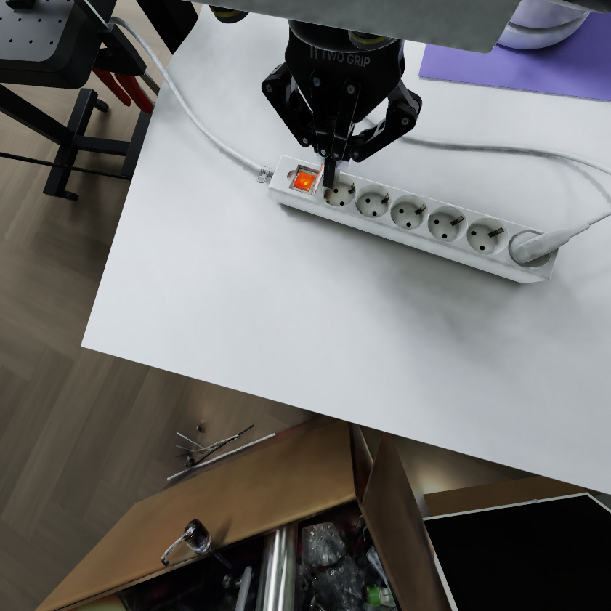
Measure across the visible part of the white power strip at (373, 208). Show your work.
Physical span ~ 34.8 cm
Edges: (260, 173), (555, 264)
Span in pixels = sqrt((555 - 260)**2 + (264 - 173)**2) = 309 px
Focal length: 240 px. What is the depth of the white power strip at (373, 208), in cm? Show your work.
Distance from the camera = focal length * physical span / span in pixels = 240 * 34.8 / 309 = 27.0 cm
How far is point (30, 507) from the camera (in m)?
1.061
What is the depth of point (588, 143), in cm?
29.4
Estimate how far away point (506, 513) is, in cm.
73.4
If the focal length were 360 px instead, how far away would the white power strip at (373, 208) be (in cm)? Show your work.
Distance from the camera = focal length * physical span / span in pixels = 360 * 34.8 / 309 = 40.5 cm
